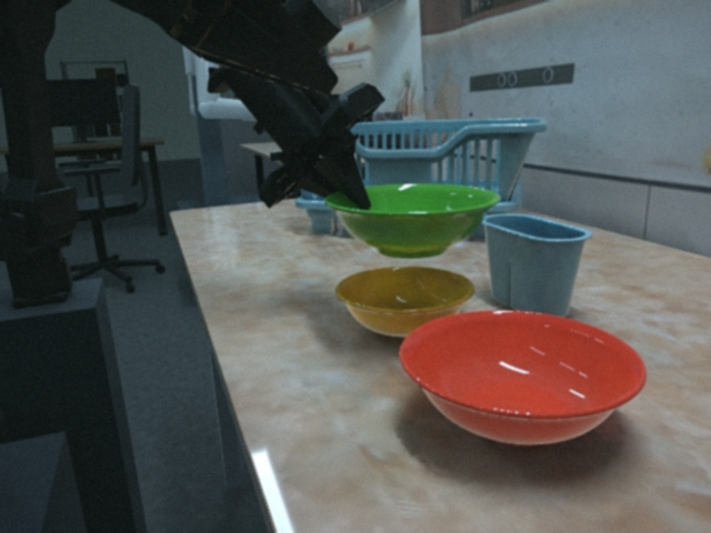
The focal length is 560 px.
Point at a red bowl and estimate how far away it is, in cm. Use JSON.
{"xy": [544, 394], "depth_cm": 44.4}
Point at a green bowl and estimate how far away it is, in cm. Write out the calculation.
Location: (418, 220)
Edge pixels: (341, 221), (481, 221)
Span in pixels = 481 − 341 = 140 px
Real span ≈ 13.1 cm
Distance from the camera = focal length × real span / span in pixels = 560 × 13.1 / 140 = 52.4 cm
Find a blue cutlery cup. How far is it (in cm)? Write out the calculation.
Location: (519, 263)
Edge pixels: (487, 253), (577, 276)
Span in pixels = √((577 − 487)² + (276 − 253)²) = 93 px
Real span ≈ 10.9 cm
Distance from the camera = focal length × real span / span in pixels = 560 × 10.9 / 93 = 65.6 cm
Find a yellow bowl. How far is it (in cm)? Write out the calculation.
Location: (392, 314)
Edge pixels: (344, 302), (464, 302)
Span in pixels = 464 − 344 = 120 px
Real span ≈ 11.7 cm
Distance from the camera = focal length × real span / span in pixels = 560 × 11.7 / 120 = 54.6 cm
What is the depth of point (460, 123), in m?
1.154
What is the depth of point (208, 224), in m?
1.183
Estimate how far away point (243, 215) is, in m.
1.262
